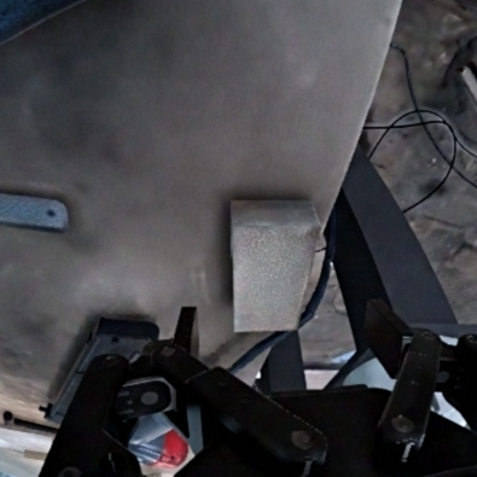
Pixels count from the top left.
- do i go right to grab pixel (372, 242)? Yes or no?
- Yes.
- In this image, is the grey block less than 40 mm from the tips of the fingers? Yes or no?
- No.
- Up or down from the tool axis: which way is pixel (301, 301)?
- Down.
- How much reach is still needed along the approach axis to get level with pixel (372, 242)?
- Around 330 mm.
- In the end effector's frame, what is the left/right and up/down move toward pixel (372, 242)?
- Right by 202 mm; down by 37 mm.
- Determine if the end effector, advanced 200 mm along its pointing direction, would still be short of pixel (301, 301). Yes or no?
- No.
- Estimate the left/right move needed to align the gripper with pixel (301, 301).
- Right by 32 mm.
